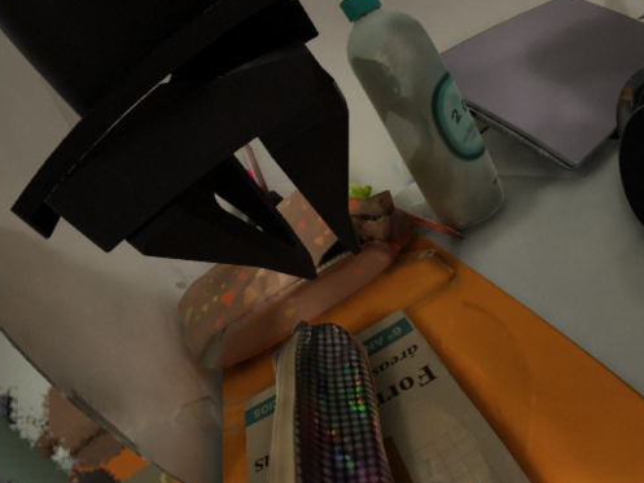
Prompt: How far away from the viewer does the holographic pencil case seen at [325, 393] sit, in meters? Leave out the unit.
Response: 0.170

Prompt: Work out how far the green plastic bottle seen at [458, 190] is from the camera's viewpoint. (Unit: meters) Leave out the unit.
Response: 0.273

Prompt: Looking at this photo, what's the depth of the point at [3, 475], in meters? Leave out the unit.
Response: 0.082

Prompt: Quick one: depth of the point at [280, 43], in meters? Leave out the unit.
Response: 0.100

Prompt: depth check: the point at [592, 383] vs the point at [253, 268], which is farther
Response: point at [253, 268]

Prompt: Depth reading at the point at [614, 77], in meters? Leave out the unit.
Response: 0.270

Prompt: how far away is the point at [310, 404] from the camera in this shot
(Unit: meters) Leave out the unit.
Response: 0.157

